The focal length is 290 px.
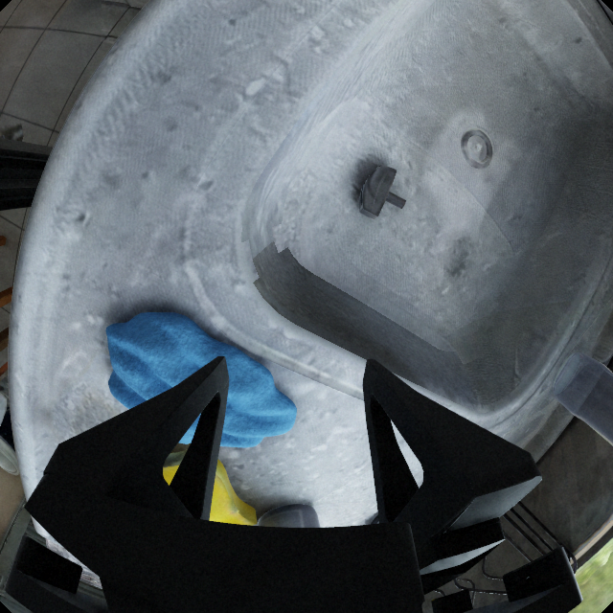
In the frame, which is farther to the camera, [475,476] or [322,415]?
[322,415]

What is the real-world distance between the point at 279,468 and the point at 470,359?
0.235 meters

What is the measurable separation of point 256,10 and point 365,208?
0.551 feet

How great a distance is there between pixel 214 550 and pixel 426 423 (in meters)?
0.052

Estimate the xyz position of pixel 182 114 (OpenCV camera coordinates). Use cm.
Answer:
(-6.3, -9.7, 11.7)

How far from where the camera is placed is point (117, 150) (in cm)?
11.7

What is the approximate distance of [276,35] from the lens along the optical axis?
0.354 ft

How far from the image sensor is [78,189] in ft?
0.372

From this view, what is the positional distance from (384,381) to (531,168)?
353 millimetres

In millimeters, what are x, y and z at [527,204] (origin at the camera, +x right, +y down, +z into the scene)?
(266, -123, 268)

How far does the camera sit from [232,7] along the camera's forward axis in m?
0.096

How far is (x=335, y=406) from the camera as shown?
190 millimetres

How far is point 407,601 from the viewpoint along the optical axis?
0.077 feet

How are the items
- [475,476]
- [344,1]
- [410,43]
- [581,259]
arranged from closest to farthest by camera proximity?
[475,476], [344,1], [410,43], [581,259]

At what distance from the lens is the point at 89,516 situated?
1.21 inches

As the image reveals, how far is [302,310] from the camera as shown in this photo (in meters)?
0.189

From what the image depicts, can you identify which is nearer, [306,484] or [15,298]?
[15,298]
